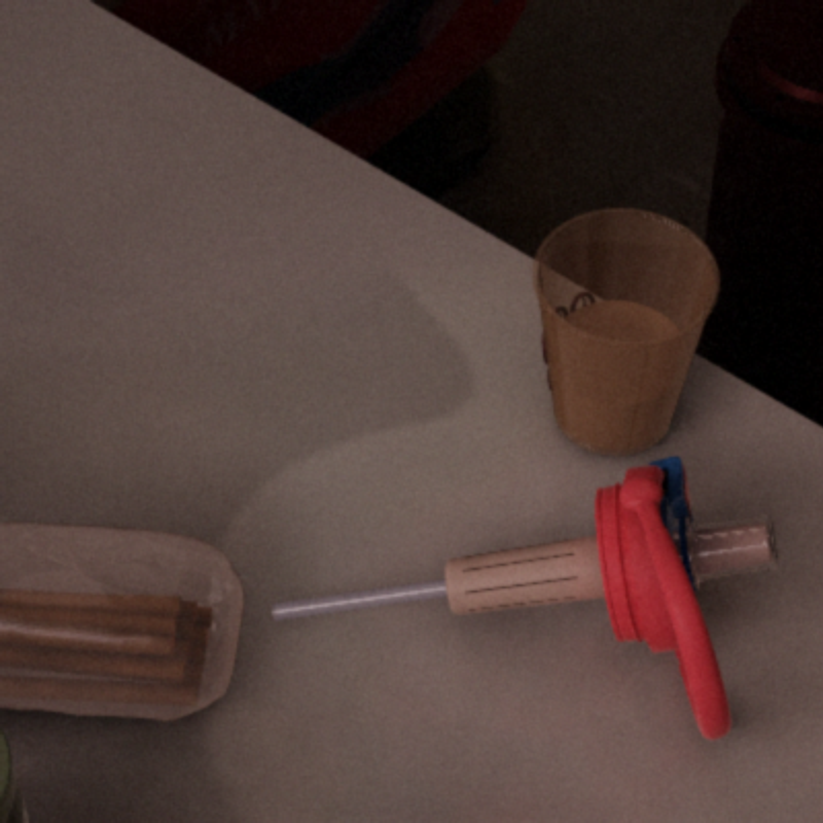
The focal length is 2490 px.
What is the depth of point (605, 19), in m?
2.73
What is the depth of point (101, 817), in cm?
112.1
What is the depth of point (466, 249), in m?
1.36
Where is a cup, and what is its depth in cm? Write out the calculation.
Location: (618, 385)
Edge pixels: (567, 436), (650, 212)
Size in the image = √((650 - 567)² + (436 - 212)²) = 239 px
Actual size ≈ 12.3 cm
Depth = focal length · actual size / size in the image = 2490 · 12.3 / 239 = 128.1 cm
